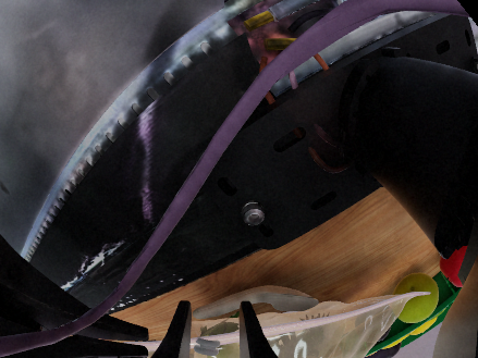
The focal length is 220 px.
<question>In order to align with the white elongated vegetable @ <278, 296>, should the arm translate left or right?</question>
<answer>Right.</answer>
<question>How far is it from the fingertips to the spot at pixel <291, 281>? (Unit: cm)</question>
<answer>10.1 centimetres.</answer>
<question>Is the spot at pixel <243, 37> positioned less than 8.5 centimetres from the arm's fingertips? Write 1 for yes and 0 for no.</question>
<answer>0</answer>
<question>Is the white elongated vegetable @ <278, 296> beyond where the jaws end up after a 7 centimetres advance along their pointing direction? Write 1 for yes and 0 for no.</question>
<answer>0</answer>
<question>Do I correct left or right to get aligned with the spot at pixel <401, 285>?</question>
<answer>Right.</answer>
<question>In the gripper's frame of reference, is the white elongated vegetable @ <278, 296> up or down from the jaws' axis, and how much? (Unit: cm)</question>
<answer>Down: 2.1 centimetres.</answer>
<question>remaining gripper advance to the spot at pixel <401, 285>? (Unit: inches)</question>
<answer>2.5 inches.</answer>
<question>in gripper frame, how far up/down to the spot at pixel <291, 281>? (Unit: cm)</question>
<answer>Down: 3.1 centimetres.</answer>
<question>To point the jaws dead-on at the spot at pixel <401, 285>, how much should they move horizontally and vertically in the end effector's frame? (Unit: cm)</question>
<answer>Right: 23.0 centimetres; down: 6.0 centimetres.</answer>
